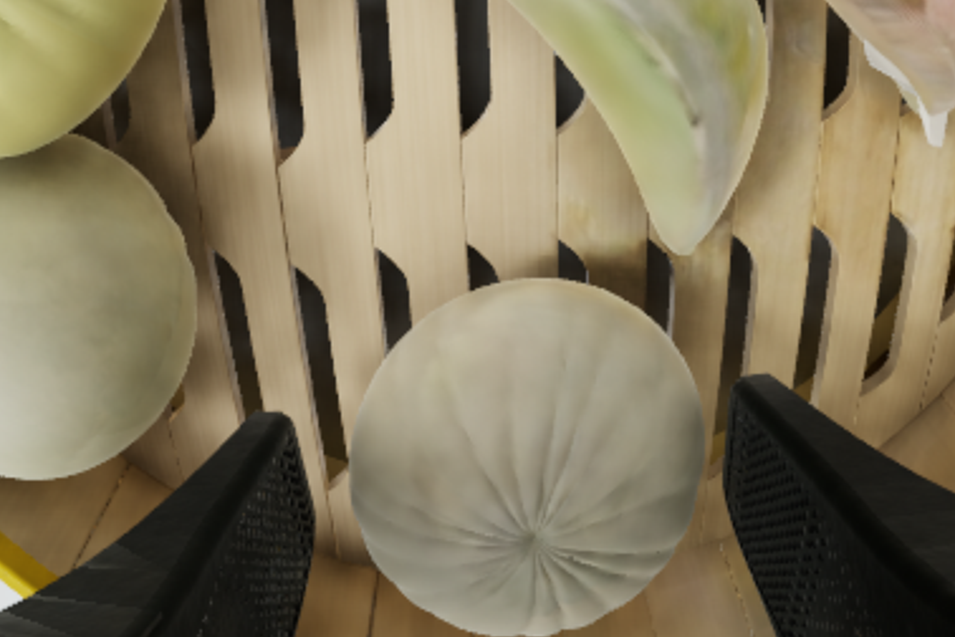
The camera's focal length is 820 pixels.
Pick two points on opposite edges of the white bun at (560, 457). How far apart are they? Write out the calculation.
True size ~ 4.7 cm
Opposite edges: (349, 457), (704, 457)
Size in pixels = 704 - 349 = 355 px
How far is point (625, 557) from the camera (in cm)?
9.8
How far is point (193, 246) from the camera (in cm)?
12.5
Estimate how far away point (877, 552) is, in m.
0.07
